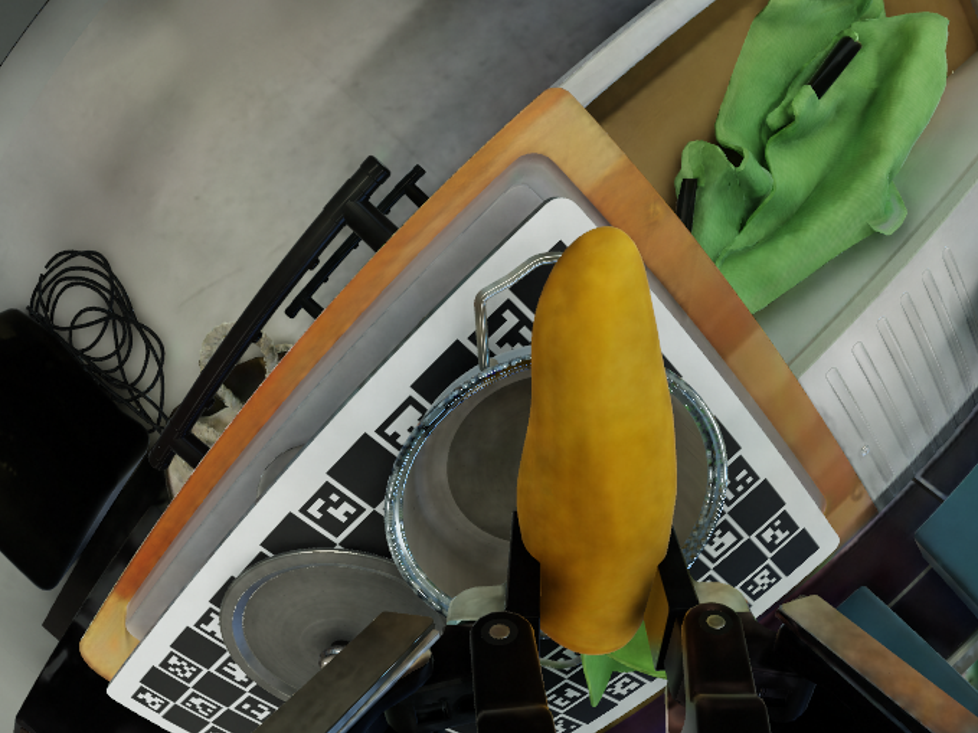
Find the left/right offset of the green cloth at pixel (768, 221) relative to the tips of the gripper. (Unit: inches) Roughly 4.6 in to the right.
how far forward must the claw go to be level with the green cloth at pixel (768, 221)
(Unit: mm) 183 mm.
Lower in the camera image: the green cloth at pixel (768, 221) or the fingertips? In the camera image, the fingertips appear lower than the green cloth at pixel (768, 221).
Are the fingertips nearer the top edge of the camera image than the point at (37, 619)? Yes.
